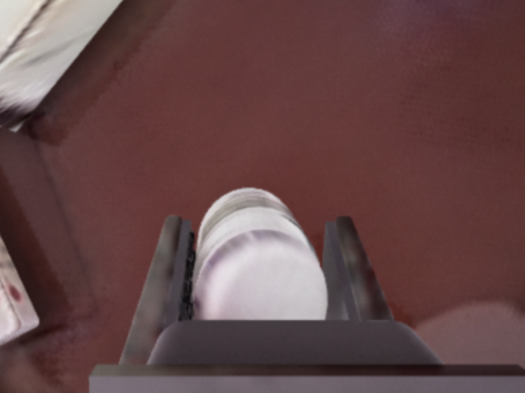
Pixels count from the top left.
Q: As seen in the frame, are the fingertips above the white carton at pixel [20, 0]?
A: no
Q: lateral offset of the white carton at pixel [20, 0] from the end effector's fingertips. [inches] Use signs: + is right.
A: -3.2
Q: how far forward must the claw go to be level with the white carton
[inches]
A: 3.7
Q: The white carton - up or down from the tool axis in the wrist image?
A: up
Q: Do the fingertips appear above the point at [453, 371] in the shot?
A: yes
